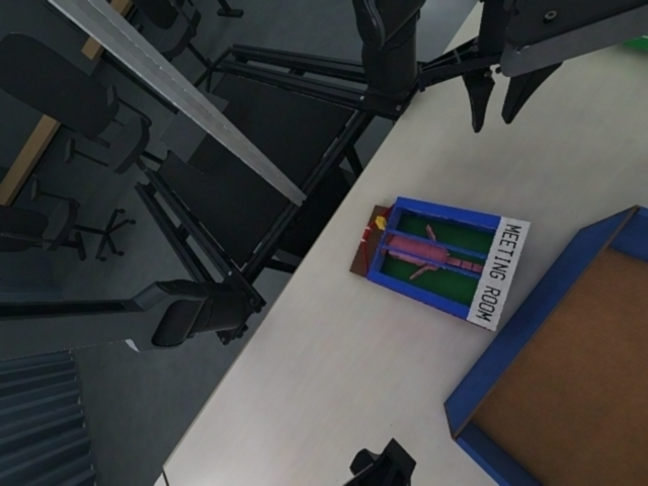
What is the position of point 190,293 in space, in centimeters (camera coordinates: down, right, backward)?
(7.7, -20.6, -31.6)

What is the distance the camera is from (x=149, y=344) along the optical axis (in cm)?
29.3

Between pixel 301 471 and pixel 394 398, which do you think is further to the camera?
pixel 301 471

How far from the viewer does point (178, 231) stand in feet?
2.209

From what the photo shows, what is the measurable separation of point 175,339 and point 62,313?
14.0 cm

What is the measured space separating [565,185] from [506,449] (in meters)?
0.361

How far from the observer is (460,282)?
306mm

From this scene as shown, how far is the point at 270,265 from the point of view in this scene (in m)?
0.773

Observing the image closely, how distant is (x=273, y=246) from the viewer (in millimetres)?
514

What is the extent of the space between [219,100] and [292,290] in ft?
2.118

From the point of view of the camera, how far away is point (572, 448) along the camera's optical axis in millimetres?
234

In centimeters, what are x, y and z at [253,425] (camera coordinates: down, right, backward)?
(35.5, -13.7, -39.8)

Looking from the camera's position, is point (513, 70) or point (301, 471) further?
point (301, 471)

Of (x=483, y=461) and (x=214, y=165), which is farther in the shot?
(x=214, y=165)

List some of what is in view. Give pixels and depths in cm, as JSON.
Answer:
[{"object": "elephant", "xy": [398, 239], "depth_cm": 31.2}]

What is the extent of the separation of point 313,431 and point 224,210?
22.20 inches

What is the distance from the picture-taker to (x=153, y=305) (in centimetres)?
27.8

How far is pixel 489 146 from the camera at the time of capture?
34.7cm
